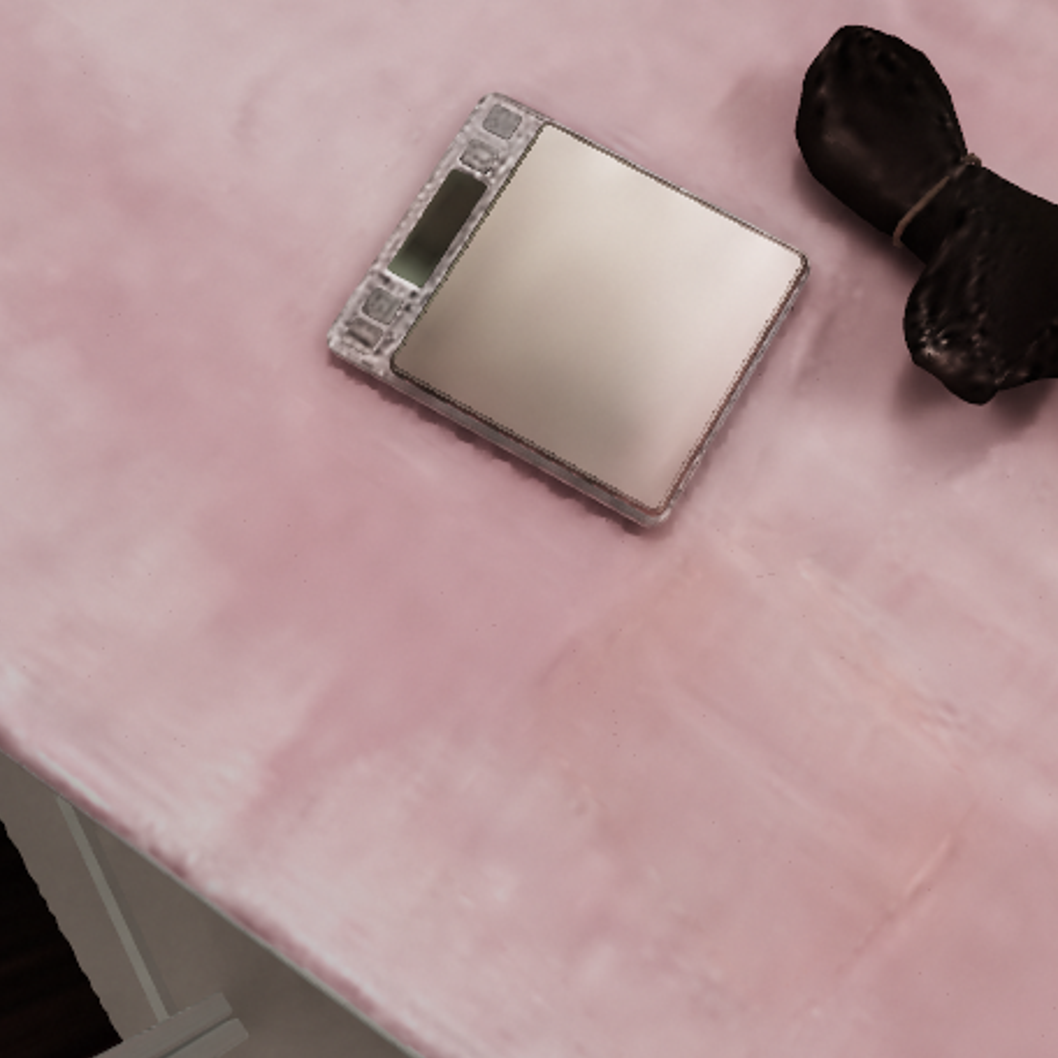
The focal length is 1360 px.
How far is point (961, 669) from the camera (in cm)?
43.0
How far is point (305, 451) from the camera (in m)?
0.443
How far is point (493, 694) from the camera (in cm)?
42.8
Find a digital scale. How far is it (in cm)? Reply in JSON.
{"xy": [562, 367], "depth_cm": 43.3}
